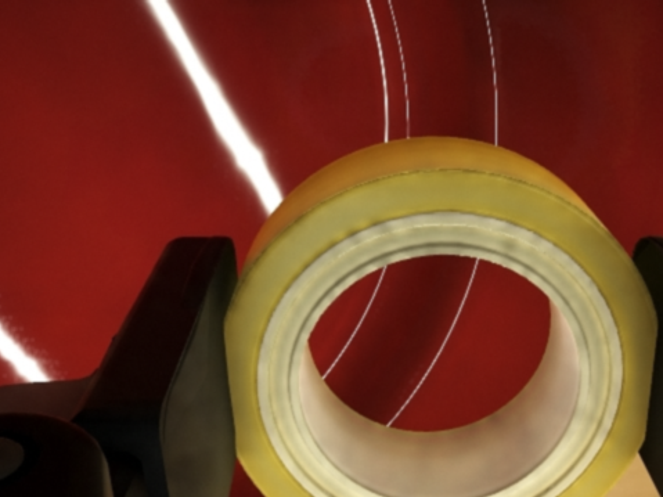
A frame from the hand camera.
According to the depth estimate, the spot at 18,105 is 15 centimeters from the camera.
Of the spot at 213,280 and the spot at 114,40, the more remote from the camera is the spot at 114,40.
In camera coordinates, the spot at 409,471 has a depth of 9 centimeters.
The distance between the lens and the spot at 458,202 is 8 centimeters.
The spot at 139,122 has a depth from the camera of 15 centimeters.
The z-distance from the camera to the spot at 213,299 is 8 centimeters.
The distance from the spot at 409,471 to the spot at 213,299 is 3 centimeters.
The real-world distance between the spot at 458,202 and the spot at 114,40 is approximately 9 centimeters.
